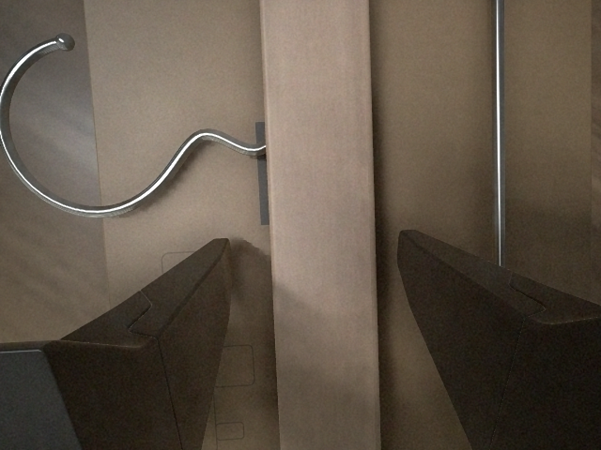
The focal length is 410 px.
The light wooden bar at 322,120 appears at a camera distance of 10.5 cm.
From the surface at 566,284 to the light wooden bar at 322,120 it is 8.7 cm.
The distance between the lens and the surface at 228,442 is 12.2 cm.
